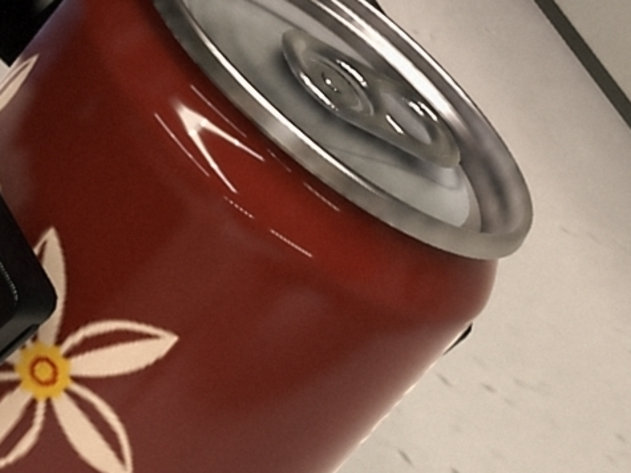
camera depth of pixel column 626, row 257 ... 71 cm
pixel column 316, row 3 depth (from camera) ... 34 cm
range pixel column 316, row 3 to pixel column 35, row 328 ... 7 cm
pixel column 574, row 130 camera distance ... 76 cm
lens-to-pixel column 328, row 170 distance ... 30 cm
